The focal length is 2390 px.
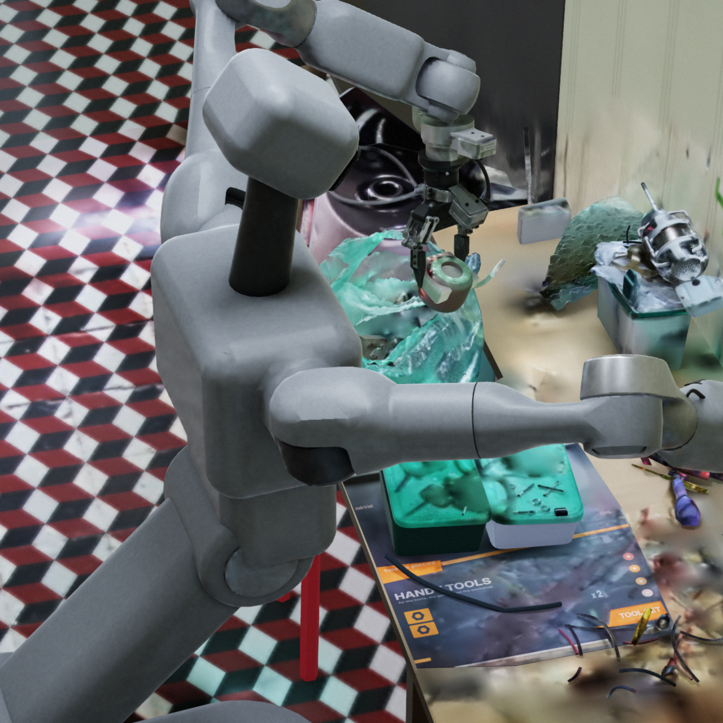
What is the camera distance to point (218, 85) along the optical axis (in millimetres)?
2741

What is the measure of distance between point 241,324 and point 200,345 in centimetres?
5.4

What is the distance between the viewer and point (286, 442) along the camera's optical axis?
2722 mm

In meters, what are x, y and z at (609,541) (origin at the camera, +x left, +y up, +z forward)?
(-0.354, -0.257, 3.409)

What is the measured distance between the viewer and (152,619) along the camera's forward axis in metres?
3.043

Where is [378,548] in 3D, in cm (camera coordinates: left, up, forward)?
(-2.4, -26.6, 339.6)

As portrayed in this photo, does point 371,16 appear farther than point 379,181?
No

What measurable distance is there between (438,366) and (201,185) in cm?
62.2

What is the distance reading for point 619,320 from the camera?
3.720m

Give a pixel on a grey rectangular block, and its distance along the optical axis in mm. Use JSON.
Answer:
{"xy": [548, 220], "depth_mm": 3991}

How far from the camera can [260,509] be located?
2954 mm

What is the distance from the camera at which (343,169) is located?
2.752 metres

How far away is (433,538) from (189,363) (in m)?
0.651

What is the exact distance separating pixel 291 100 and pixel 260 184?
14.1 centimetres

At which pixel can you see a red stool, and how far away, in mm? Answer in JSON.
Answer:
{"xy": [309, 626], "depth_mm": 3986}

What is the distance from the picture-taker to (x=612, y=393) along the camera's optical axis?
2641mm

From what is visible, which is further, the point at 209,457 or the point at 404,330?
the point at 404,330

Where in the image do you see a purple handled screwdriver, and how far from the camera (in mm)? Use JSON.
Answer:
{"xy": [686, 507], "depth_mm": 3430}

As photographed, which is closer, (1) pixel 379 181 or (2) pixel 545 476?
(2) pixel 545 476

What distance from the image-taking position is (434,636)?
325.2 centimetres

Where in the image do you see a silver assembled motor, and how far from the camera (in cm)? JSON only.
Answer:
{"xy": [660, 226], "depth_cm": 365.8}

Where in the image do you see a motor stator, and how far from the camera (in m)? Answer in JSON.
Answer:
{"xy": [443, 291], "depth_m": 3.457}
